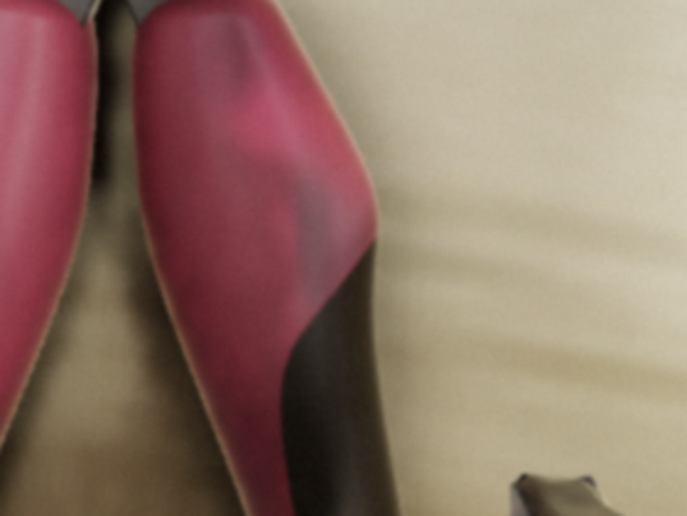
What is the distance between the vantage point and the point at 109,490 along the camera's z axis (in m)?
0.152

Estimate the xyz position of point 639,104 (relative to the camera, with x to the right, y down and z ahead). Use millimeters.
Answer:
(25, -13, 146)

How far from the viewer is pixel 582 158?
14.7 cm

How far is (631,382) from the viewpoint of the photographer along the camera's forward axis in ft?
0.498

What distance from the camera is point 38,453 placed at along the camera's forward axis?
0.495 feet

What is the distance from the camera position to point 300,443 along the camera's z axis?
0.447 ft

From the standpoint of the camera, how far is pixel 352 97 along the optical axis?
145 millimetres

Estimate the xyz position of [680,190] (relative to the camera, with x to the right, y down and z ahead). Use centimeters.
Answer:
(2.9, -0.6, 14.8)

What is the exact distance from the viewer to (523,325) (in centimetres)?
15.0

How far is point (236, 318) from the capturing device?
13.4 cm

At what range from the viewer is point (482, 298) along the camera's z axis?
14.9cm
